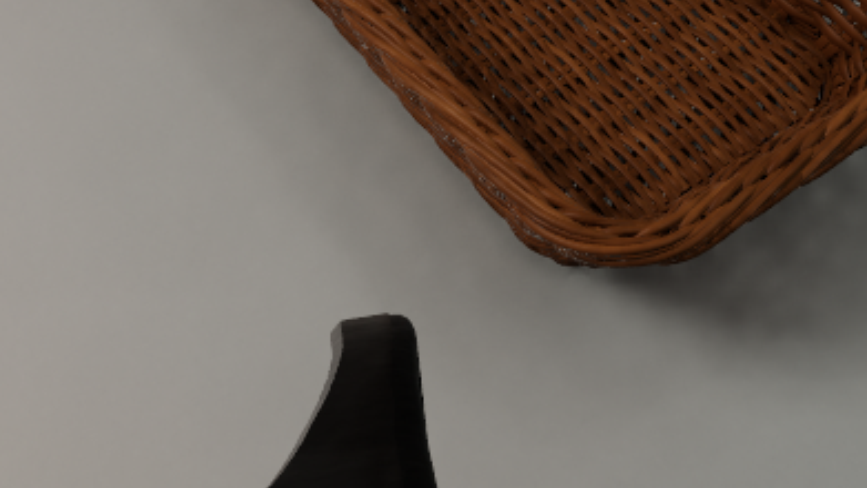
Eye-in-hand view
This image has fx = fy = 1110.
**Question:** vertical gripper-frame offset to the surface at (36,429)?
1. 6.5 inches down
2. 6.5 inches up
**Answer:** 1. 6.5 inches down

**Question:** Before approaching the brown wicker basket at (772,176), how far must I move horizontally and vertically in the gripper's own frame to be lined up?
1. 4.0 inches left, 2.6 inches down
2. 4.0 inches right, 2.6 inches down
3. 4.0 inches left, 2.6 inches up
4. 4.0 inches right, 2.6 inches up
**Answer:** 2. 4.0 inches right, 2.6 inches down

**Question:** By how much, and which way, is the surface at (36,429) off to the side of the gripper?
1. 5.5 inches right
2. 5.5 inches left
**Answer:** 2. 5.5 inches left

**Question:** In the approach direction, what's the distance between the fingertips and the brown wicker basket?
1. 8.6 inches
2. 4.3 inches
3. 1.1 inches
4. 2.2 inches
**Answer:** 1. 8.6 inches

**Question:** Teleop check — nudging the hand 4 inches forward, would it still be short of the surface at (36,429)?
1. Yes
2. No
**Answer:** 1. Yes

